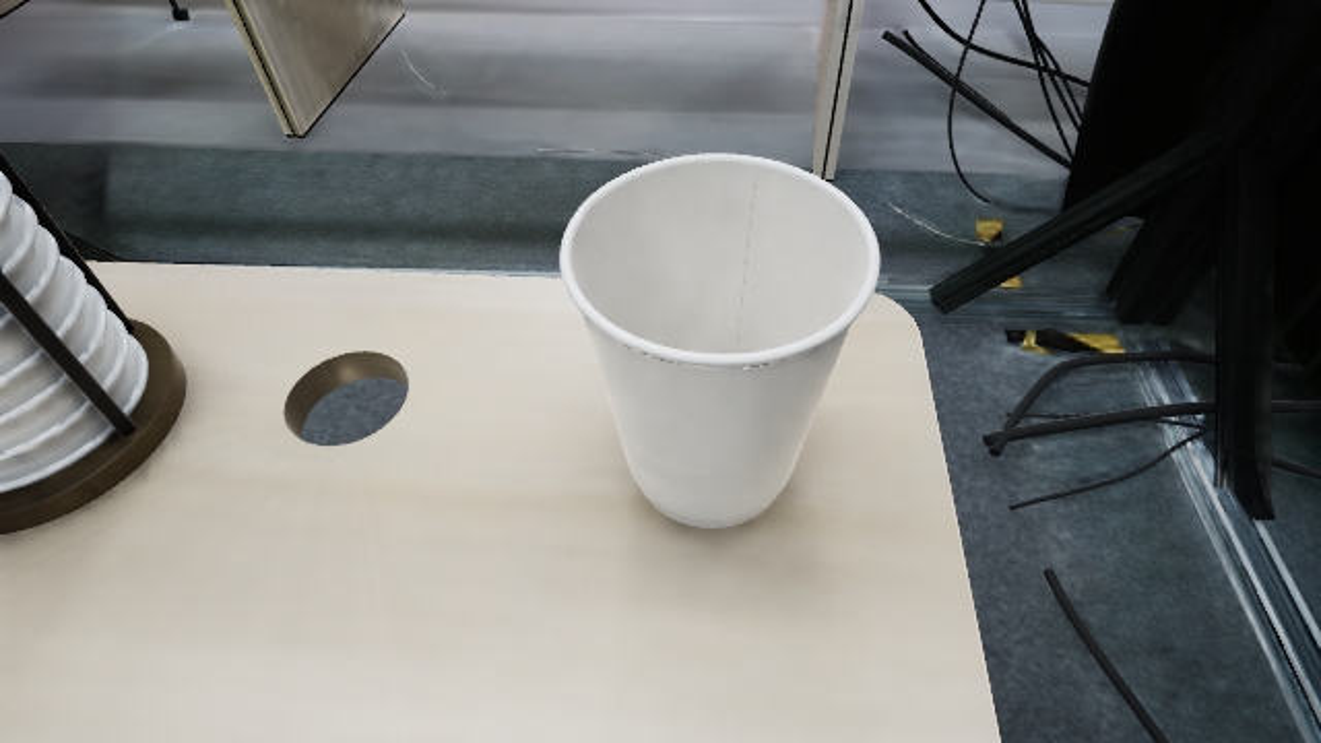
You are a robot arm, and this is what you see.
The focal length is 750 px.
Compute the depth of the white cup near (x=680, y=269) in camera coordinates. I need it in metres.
0.263 m
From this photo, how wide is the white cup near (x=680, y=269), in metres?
0.083 m
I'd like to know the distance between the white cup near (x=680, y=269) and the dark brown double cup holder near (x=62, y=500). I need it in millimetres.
246 mm
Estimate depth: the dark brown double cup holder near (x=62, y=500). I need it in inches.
11.0 in
